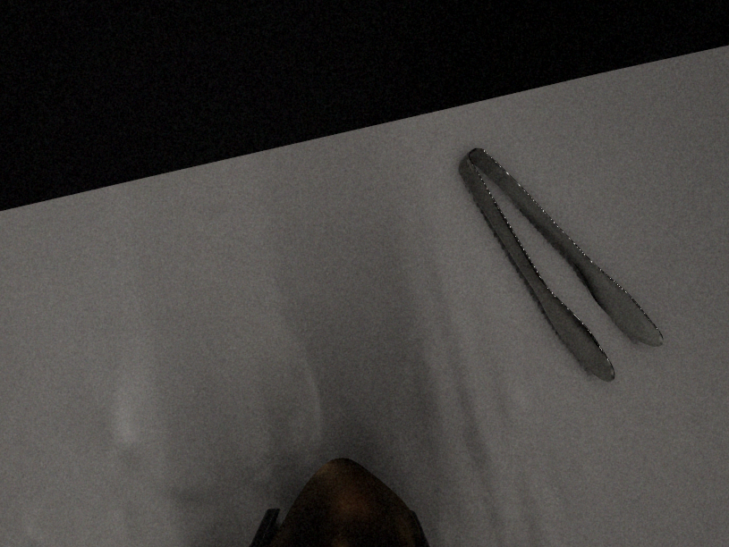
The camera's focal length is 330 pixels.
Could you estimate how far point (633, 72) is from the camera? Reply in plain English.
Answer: It's 35.3cm away.
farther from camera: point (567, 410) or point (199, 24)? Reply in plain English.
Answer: Point (199, 24) is further.
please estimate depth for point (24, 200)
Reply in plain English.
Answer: Depth: 103.1cm.
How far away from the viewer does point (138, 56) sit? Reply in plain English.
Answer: Approximately 113.5cm.
